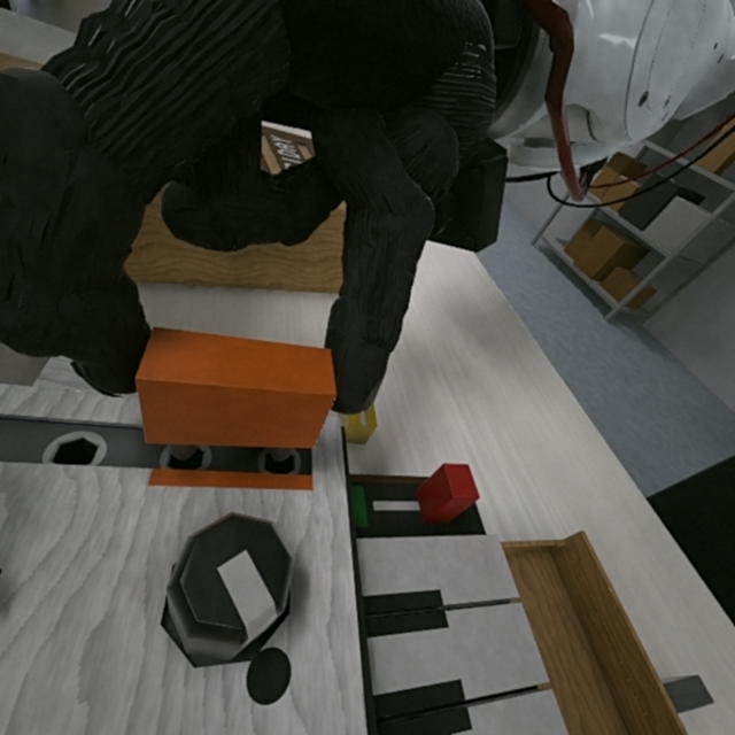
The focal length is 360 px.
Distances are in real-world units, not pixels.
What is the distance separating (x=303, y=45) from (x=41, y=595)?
0.125m

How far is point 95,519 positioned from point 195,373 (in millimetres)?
49

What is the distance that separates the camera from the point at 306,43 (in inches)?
2.68

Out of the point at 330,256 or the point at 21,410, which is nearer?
the point at 21,410

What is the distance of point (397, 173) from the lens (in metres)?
0.097

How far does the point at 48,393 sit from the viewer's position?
0.105 metres

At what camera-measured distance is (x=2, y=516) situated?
83 millimetres

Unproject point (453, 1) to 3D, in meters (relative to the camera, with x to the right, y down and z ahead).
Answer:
(0.021, -0.091, 0.089)

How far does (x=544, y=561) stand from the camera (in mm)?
212

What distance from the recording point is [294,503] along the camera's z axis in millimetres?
108

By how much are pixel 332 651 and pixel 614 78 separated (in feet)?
0.760

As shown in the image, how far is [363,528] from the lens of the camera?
15.3 centimetres

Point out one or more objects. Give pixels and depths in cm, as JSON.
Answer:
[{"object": "orange connector", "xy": [177, 395], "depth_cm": 7.7}]

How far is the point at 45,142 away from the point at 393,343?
76 millimetres

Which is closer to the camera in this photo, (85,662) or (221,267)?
(85,662)

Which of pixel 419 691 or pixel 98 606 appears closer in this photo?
pixel 98 606

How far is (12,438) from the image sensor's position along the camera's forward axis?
0.318 feet

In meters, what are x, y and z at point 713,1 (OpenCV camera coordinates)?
(0.199, -0.210, 0.206)
